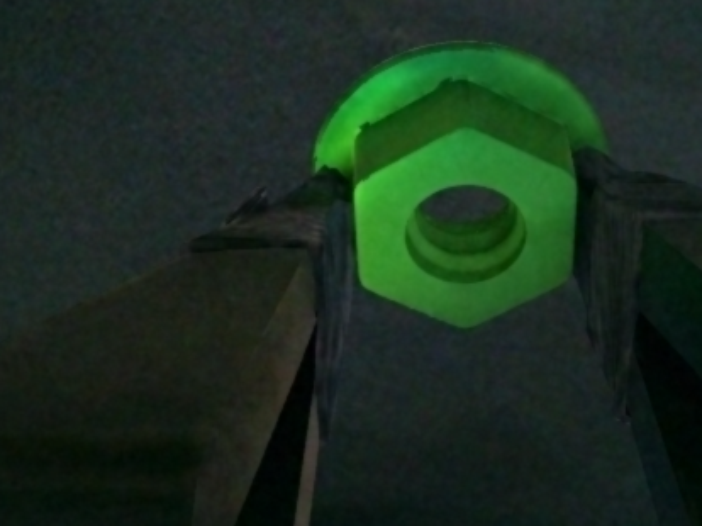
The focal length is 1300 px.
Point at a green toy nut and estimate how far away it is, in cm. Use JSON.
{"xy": [526, 155], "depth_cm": 13.5}
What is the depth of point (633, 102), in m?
0.208
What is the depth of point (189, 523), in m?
0.074
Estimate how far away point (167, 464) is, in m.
0.076
